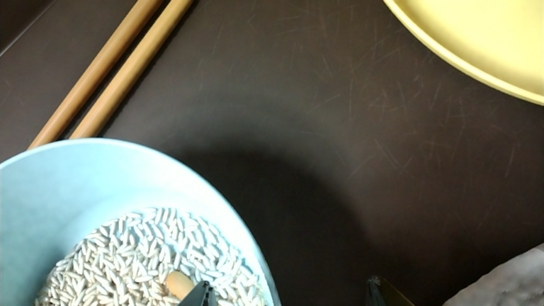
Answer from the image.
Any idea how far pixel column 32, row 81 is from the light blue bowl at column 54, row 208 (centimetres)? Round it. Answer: 7 cm.
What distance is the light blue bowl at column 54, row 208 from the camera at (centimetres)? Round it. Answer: 15 cm.
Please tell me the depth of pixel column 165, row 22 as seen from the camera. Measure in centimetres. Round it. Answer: 17 cm.
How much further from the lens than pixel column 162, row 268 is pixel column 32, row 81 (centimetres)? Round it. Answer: 4 cm.
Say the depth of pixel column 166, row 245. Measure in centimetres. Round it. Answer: 15 cm.
